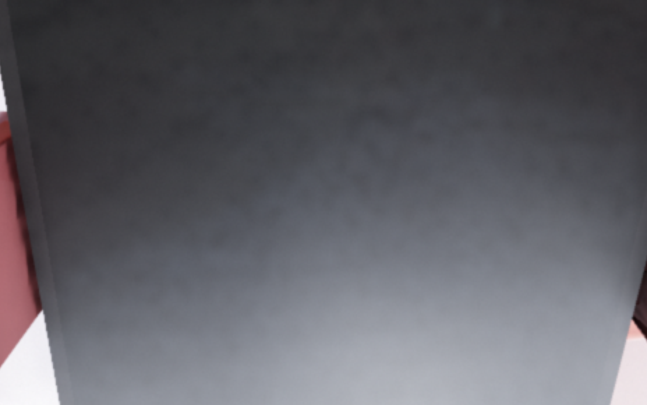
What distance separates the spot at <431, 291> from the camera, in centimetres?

7.1 centimetres

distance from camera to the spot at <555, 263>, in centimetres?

7.0 centimetres

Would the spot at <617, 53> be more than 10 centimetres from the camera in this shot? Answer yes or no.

No

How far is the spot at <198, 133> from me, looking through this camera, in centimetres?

6.4 centimetres

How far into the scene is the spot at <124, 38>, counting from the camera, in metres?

0.061 metres

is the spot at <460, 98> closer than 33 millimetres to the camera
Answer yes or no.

No

